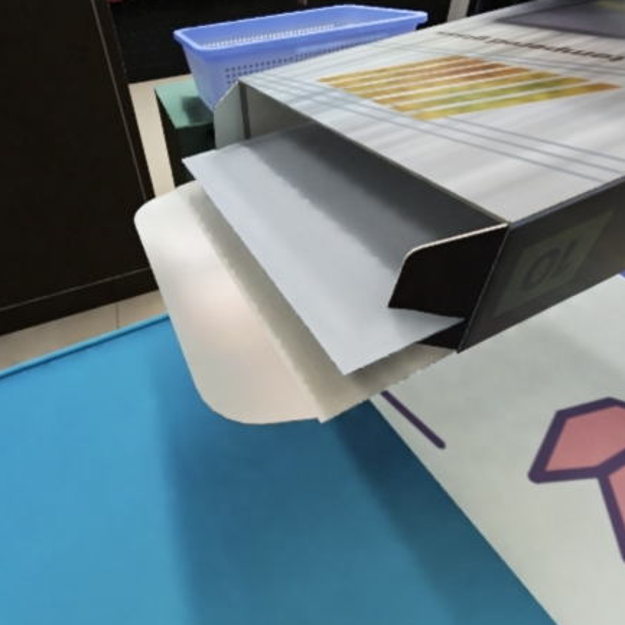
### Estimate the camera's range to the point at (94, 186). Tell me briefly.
Looks like 0.582 meters.

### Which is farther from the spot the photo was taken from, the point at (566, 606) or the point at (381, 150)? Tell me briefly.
The farther one is the point at (566, 606).

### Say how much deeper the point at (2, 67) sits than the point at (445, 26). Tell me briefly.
Close to 0.284 meters.

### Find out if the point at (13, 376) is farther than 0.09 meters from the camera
yes

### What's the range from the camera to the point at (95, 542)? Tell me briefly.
0.108 meters.

